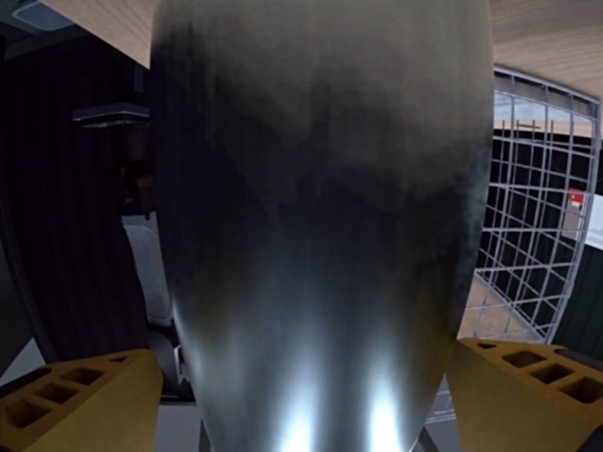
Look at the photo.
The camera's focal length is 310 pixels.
> In this image, which is closer: the spot at (x=98, y=235) or the wire rack located at (x=480, y=323)?
1. the spot at (x=98, y=235)
2. the wire rack located at (x=480, y=323)
2
> What depth does the camera see the spot at (x=596, y=369) at?
1. 4.2 centimetres
2. 18.2 centimetres
3. 8.7 centimetres
4. 38.2 centimetres
1
> Does the camera see the spot at (x=123, y=331) from a shorter distance than the spot at (x=276, y=267)?
1. No
2. Yes
1
> Range to the spot at (x=181, y=377)?
1. 28.5 centimetres
2. 85.4 centimetres
3. 49.3 centimetres
3
> In terms of depth, which comes first from the camera: the spot at (x=174, y=130) or the spot at (x=78, y=100)?
1. the spot at (x=78, y=100)
2. the spot at (x=174, y=130)
2
